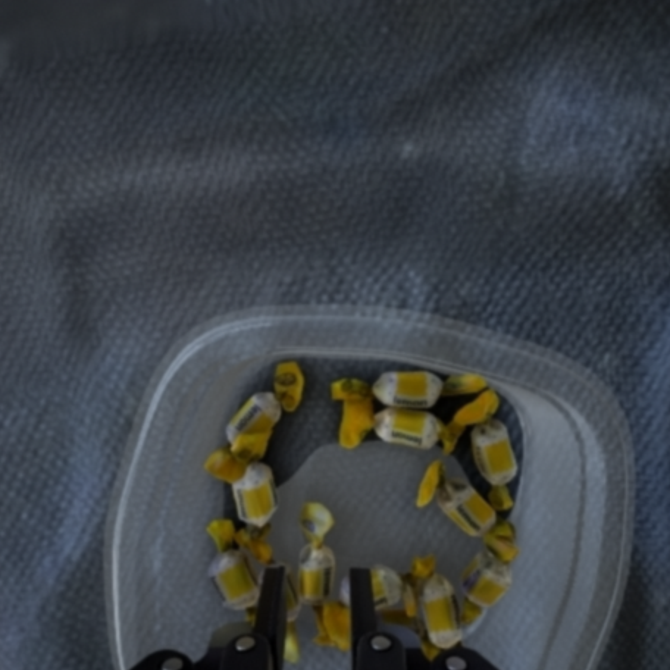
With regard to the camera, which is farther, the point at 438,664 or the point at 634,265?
the point at 634,265

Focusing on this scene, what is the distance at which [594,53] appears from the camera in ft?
0.696

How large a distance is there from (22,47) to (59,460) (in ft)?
0.554

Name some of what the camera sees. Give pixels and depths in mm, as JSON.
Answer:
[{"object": "sweet", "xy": [318, 560], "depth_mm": 220}]

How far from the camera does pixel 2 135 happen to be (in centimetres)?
21.1

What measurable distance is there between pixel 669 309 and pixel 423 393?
109mm

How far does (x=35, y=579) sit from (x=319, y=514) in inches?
4.98

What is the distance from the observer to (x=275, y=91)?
0.671 feet

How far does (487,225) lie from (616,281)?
6.1 cm

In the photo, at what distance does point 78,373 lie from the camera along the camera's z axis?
0.221 m

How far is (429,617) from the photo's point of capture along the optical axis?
221 mm

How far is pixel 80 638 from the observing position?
231 millimetres

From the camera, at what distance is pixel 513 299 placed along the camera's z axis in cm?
22.4

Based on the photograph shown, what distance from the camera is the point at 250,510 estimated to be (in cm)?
21.5

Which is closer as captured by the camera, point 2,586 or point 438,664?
point 438,664

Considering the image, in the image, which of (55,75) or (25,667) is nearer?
(55,75)

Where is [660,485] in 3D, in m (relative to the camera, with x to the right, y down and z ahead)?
(0.140, 0.065, 0.228)

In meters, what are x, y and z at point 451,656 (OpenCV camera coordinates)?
(0.029, 0.079, 0.131)
